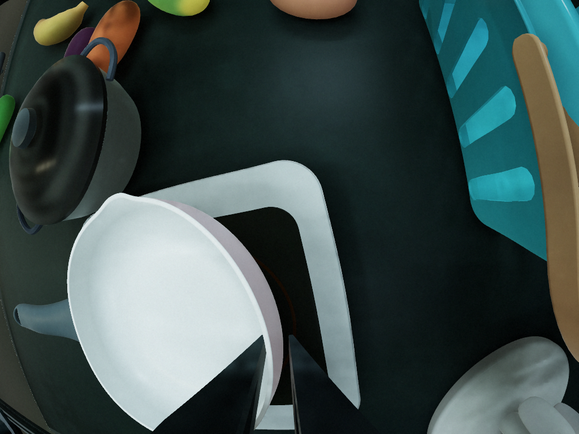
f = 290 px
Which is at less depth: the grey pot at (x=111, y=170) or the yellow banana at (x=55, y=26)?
I'd say the grey pot.
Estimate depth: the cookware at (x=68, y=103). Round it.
Around 12 cm.
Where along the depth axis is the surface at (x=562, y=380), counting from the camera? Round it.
Roughly 13 cm.
